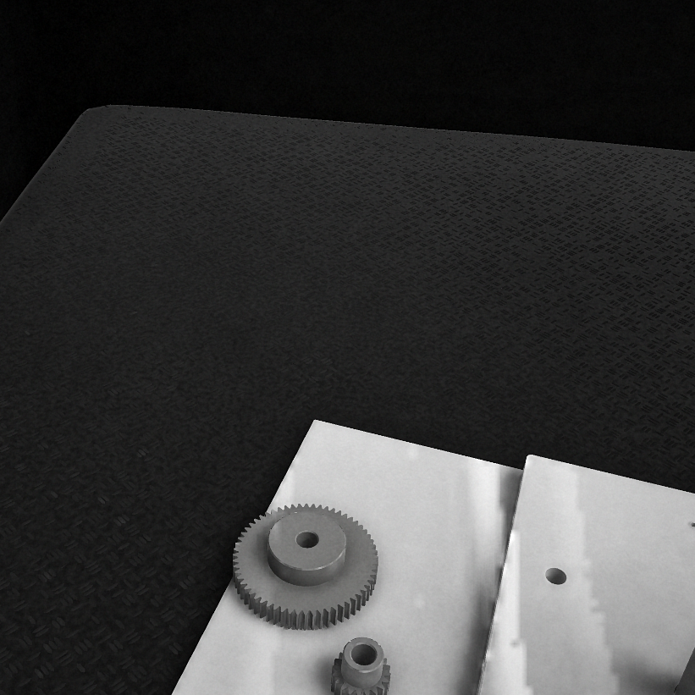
Looking at this photo, would you say point (661, 239) is nearer to the camera than the large grey round gear at (322, 564)?
Answer:
No
Can you tell how far the small grey gear at (362, 659) is from the camera in millimeters?
Answer:
Approximately 363 millimeters
Depth estimate for point (29, 686), please. Report lengths in millimeters.
Answer:
Approximately 365 millimeters
What's the spatial distance between the small grey gear at (362, 659) and point (29, 686) in millimeters?
Answer:
Approximately 129 millimeters
How far does the camera sit from point (554, 487) in millimeters?
Answer:
Approximately 444 millimeters
Can you tell if point (250, 430) is closer to the camera than point (383, 643)?
Answer:
No
Which is nearest the camera out of point (632, 380) and point (217, 601)?
Answer:
Point (217, 601)
If you measured straight from point (554, 487) to the large grey round gear at (322, 564) with a ruler, what would you get in millimeters?
Answer:
Approximately 125 millimeters
